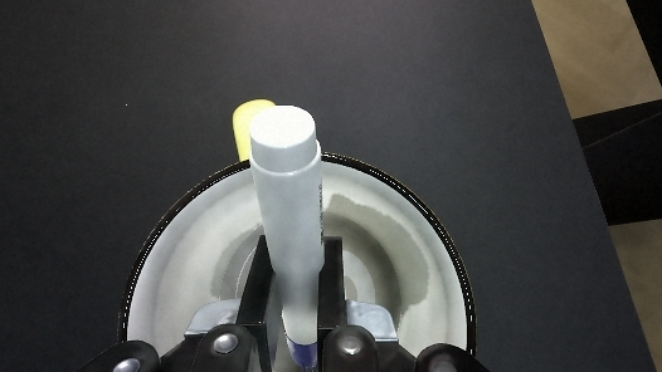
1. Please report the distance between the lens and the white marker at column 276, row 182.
3.0 inches.
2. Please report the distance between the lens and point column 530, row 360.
7.3 inches.
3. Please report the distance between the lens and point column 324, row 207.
6.7 inches.
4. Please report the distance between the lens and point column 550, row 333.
7.4 inches.
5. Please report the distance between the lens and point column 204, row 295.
6.0 inches.
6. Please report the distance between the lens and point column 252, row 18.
8.6 inches.
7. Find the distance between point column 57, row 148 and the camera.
It's roughly 8.0 inches from the lens.
